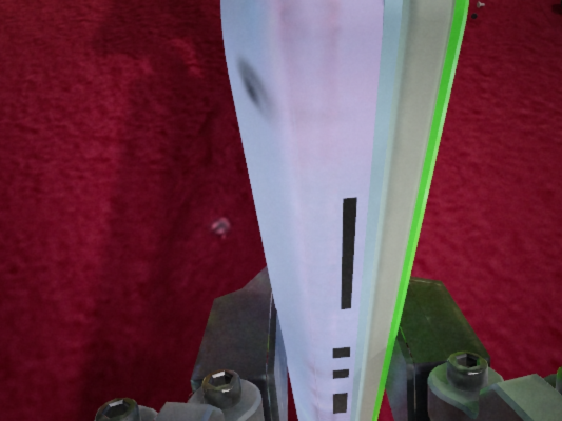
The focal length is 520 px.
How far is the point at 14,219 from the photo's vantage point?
0.312m

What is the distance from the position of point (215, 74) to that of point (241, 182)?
4.10 inches

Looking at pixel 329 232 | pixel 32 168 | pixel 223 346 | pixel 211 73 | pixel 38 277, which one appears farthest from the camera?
pixel 211 73

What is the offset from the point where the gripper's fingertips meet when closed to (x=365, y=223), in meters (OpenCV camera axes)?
(-0.001, -0.013, -0.080)

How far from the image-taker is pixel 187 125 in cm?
34.5

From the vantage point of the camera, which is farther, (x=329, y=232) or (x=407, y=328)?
(x=407, y=328)

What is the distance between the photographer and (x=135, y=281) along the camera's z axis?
0.278 metres

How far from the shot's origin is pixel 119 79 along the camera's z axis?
0.380 metres

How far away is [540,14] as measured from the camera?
0.378m

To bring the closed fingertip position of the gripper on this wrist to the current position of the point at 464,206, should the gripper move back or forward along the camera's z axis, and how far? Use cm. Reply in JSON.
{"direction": "forward", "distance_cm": 14.9}

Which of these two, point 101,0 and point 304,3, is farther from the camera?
point 101,0

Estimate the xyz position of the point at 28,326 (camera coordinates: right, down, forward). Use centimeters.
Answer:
(-12.8, 5.9, 26.9)

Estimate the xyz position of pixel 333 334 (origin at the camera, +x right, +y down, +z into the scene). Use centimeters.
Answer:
(0.8, 1.9, 7.9)

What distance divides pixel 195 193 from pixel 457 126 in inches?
6.54

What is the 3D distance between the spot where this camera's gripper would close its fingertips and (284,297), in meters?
0.055

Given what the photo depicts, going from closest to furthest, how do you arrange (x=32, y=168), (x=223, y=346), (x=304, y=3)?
(x=304, y=3) → (x=223, y=346) → (x=32, y=168)

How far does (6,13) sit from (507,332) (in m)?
0.453

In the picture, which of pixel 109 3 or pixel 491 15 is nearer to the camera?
pixel 491 15

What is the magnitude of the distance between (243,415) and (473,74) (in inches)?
13.12

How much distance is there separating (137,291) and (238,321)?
19.6 cm

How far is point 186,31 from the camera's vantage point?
1.335ft

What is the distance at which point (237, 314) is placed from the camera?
95mm

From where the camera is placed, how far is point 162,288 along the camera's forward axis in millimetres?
274

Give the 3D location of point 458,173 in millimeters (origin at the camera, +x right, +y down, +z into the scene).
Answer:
(103, -22, 300)

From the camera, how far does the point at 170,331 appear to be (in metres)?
0.260

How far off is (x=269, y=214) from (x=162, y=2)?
1.370 feet

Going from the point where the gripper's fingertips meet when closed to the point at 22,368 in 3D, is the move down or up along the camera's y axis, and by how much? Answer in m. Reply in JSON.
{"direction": "down", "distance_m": 0.062}
